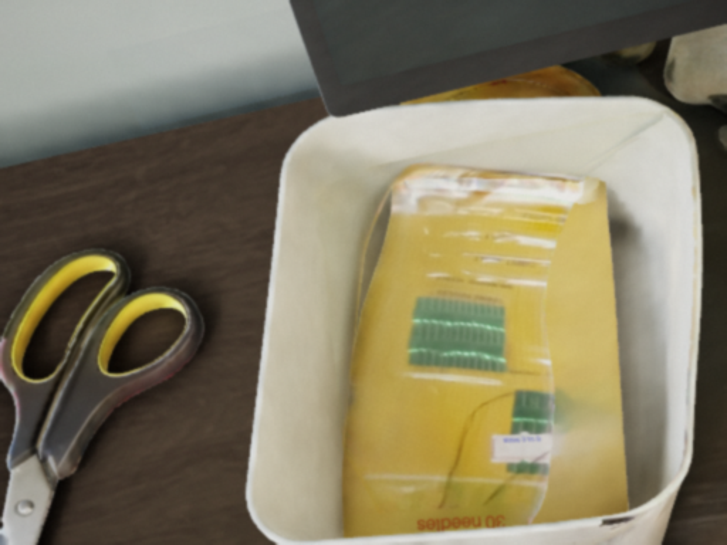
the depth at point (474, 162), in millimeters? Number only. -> 967
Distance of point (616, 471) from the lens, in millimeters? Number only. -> 908
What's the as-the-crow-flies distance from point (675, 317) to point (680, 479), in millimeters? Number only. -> 119
